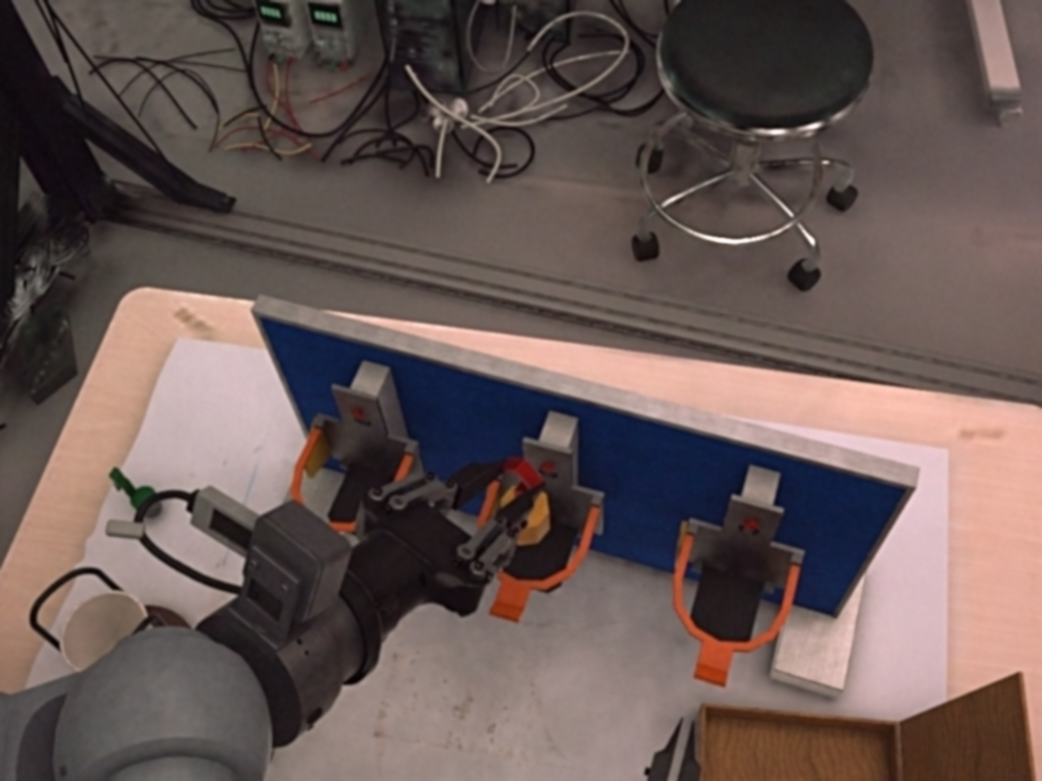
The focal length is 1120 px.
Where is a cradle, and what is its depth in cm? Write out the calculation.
Position in the image: (735, 547)
Edges: (707, 682), (752, 499)
Apparent span = √((752 - 707)² + (682 - 499)²) = 188 px
True span ≈ 12.8 cm
Distance from the camera = focal length · true span / apparent span = 1120 · 12.8 / 188 = 76.3 cm
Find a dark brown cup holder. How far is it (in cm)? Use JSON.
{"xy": [46, 593], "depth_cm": 90.1}
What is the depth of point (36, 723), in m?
0.52
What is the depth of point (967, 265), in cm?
197.4
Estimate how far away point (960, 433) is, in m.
1.11
